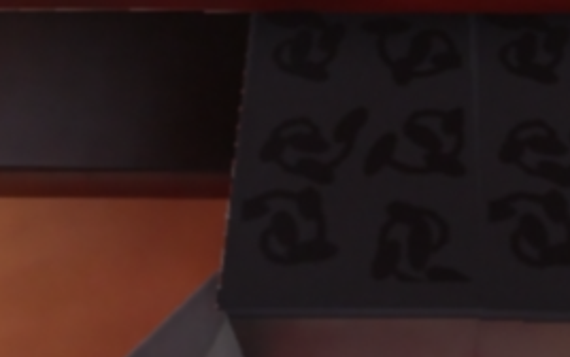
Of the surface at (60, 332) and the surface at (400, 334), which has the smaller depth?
the surface at (400, 334)
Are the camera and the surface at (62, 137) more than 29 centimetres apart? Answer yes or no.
no
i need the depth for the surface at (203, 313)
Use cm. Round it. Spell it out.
eight centimetres
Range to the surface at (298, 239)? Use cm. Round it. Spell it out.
eight centimetres
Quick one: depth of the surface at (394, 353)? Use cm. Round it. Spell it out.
eight centimetres
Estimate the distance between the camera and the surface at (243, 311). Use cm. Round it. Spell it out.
eight centimetres
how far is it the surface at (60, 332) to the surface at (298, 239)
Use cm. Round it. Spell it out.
eleven centimetres
